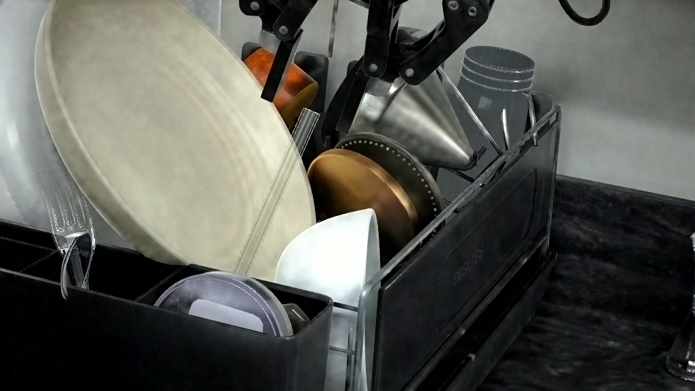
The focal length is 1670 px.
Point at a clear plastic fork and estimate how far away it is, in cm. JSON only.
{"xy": [60, 231], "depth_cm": 93.8}
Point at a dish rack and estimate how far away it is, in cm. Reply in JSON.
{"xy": [478, 288], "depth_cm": 111.8}
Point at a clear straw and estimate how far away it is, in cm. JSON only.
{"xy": [309, 117], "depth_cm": 89.7}
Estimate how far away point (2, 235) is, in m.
0.975
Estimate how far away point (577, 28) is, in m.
1.242
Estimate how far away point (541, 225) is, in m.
1.253
